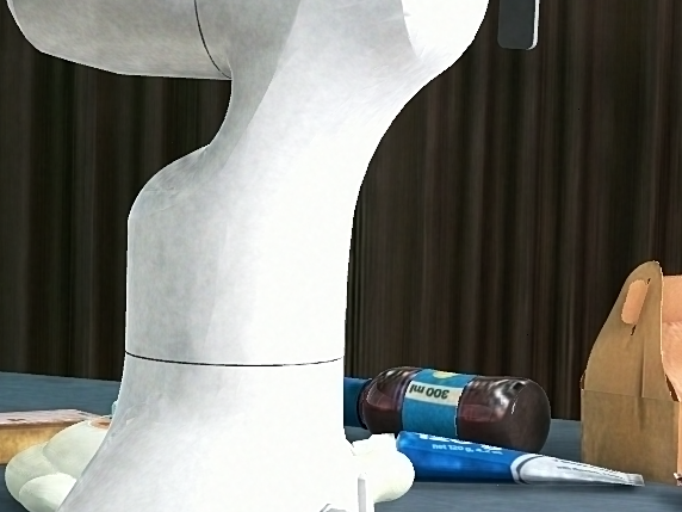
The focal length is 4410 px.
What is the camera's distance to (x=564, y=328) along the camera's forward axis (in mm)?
3376

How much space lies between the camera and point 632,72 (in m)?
3.350

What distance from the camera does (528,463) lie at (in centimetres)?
281.8

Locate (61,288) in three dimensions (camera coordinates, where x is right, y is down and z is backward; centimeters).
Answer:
(-21.9, 2.5, -345.3)

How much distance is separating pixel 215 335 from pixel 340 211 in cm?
8.9

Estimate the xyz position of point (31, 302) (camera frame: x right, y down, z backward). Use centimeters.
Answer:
(-24.2, 3.6, -345.8)

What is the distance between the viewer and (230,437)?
7.093ft

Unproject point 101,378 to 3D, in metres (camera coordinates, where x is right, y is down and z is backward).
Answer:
(-0.187, 0.096, -3.451)

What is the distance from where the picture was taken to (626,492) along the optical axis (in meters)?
2.813

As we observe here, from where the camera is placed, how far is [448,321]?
339.2cm

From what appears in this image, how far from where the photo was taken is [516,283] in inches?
133.09

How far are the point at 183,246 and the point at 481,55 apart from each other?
1.224 m

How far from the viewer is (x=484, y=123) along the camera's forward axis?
3376 mm

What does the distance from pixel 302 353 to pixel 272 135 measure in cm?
11.2

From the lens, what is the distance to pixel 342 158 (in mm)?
2172

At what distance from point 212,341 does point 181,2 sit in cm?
16.7
